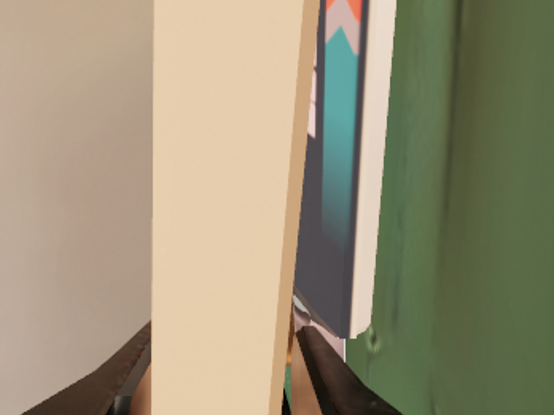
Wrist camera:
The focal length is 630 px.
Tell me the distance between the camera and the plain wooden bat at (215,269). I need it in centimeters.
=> 8.8 centimetres
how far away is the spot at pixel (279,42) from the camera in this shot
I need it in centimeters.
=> 8.0 centimetres
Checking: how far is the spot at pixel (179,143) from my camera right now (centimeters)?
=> 8.4 centimetres
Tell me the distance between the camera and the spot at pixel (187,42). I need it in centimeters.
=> 7.9 centimetres
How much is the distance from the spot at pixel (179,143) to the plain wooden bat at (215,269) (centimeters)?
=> 1.8 centimetres
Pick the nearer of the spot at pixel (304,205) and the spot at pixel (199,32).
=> the spot at pixel (199,32)
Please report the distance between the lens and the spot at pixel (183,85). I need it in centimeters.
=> 8.1 centimetres
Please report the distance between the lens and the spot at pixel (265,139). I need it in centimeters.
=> 8.4 centimetres
